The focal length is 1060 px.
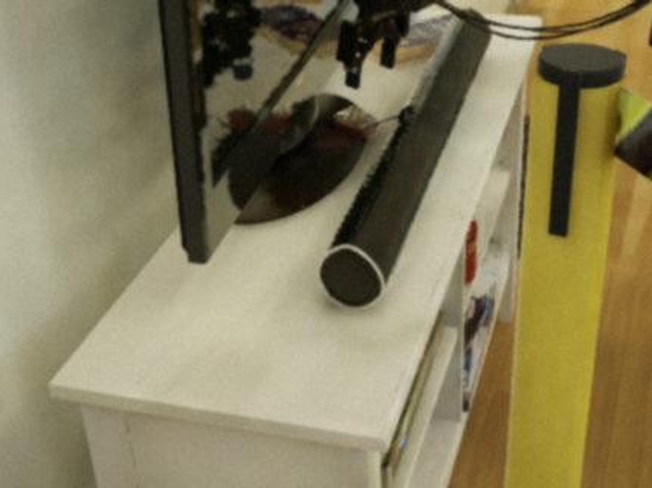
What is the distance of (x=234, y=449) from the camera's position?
43.40 inches

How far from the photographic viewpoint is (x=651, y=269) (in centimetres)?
244.5

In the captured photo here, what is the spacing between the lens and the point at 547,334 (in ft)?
2.707

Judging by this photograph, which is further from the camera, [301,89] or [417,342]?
[301,89]

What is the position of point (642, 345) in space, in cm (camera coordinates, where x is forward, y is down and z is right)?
(219.6, 21.0, 65.4)

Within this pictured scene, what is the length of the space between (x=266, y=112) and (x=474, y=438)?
35.00 inches

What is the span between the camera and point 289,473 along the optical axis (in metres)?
1.098

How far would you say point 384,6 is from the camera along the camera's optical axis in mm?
1444

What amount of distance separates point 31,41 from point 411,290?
50.4 cm

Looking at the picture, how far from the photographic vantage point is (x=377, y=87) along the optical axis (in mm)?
1739

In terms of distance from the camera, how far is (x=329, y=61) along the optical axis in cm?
163.8

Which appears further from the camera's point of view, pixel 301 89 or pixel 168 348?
pixel 301 89

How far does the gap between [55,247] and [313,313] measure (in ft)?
1.051

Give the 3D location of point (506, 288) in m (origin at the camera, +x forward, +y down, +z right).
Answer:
(2.253, 0.096, 0.382)

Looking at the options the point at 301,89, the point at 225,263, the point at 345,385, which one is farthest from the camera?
the point at 301,89

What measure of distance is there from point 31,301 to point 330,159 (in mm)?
479

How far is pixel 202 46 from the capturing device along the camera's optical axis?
1.115m

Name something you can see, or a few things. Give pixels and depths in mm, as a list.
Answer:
- post (547, 272): 800 mm
- black soundbar (382, 223): 1210 mm
